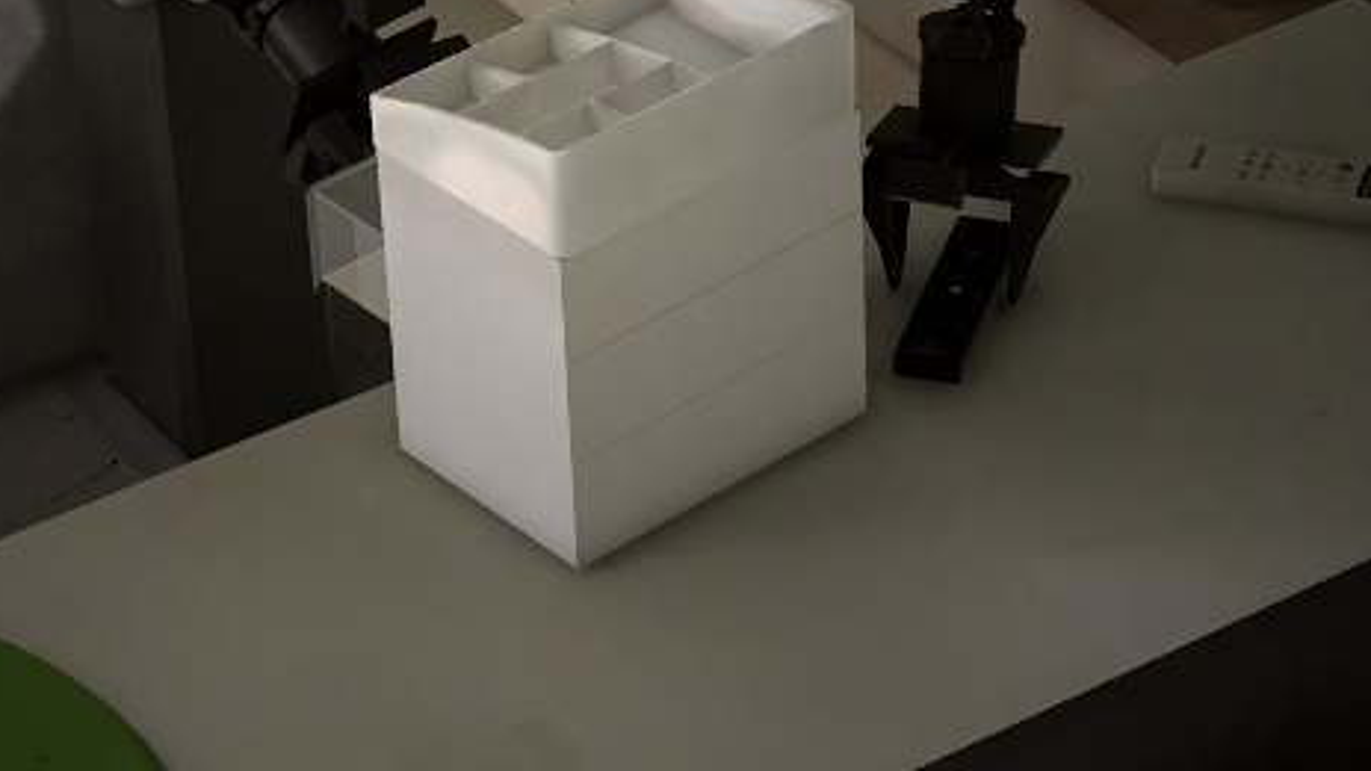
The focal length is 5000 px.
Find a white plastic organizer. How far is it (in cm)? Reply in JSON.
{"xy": [701, 246], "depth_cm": 270.0}
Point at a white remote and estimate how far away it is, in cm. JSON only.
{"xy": [1263, 166], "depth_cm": 301.2}
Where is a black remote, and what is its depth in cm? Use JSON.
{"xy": [952, 317], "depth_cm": 289.9}
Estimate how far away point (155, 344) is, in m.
3.381
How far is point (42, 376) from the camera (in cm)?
348.5
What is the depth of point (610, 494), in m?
2.730
